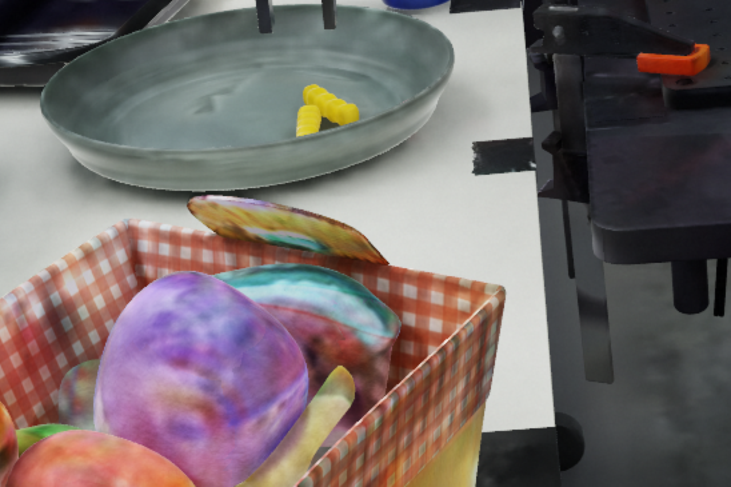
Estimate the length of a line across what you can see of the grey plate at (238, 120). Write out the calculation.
Physical size ≈ 24.4 cm
Edges: (45, 123), (451, 72)
Size in the image = sqrt((451 - 45)^2 + (123 - 72)^2) = 409 px
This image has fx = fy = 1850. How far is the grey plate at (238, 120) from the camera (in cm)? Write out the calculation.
Depth = focal length * physical size / size in the image = 1850 * 24.4 / 409 = 110.4 cm
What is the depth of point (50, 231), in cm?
102.1
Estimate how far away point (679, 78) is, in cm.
108.4
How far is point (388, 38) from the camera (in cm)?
118.5
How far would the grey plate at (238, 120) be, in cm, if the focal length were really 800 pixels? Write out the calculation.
Depth = focal length * physical size / size in the image = 800 * 24.4 / 409 = 47.7 cm
